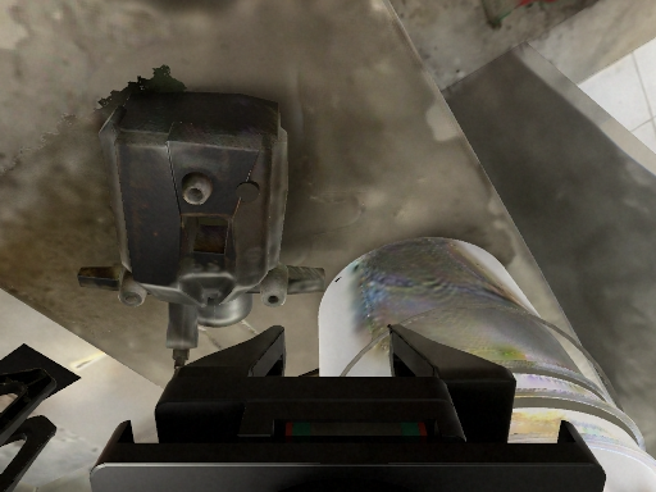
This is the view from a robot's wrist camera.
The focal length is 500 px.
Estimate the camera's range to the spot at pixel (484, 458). 9.7cm
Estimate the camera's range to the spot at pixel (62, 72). 27.6cm
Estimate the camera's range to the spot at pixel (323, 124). 30.7cm
